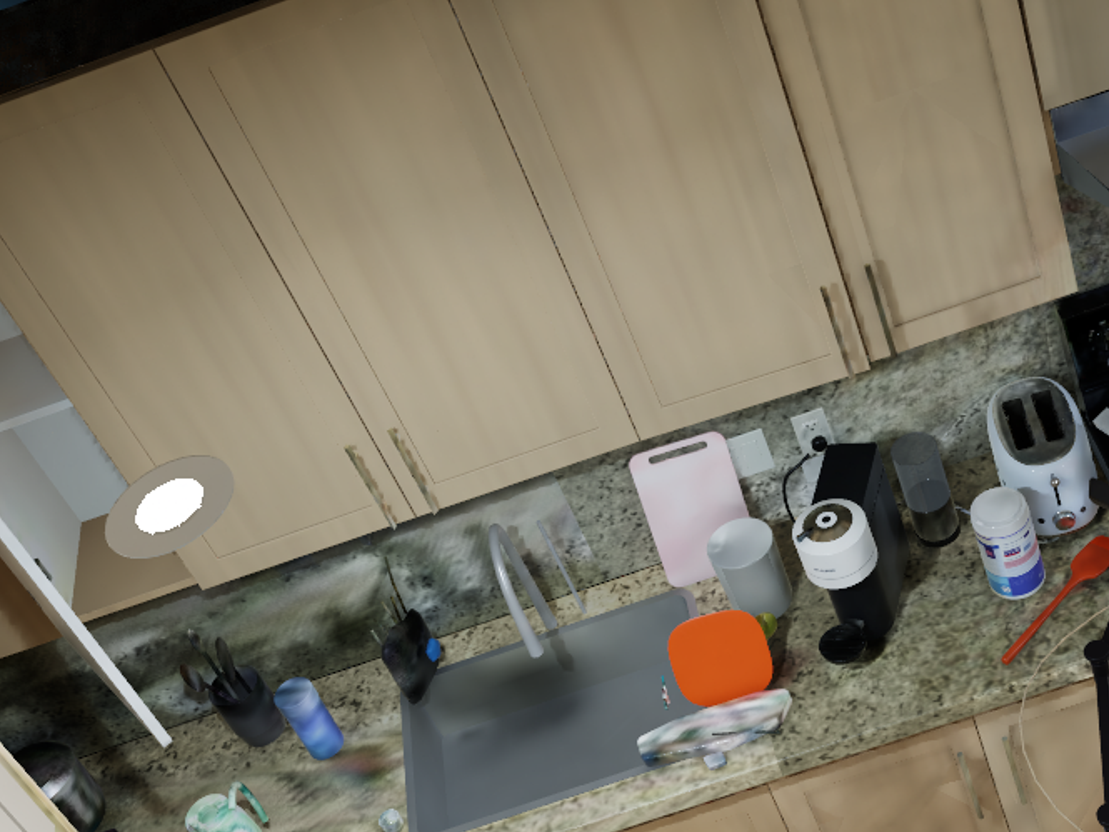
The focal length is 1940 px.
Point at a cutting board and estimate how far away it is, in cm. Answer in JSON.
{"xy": [697, 491], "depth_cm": 385.9}
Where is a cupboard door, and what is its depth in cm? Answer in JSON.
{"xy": [951, 184], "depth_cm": 317.9}
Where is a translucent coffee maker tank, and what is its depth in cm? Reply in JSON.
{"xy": [914, 456], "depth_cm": 368.2}
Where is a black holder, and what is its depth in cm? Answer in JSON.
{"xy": [419, 667], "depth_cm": 391.2}
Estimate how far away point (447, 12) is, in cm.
283.5
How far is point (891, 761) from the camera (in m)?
3.659
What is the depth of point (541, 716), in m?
4.044
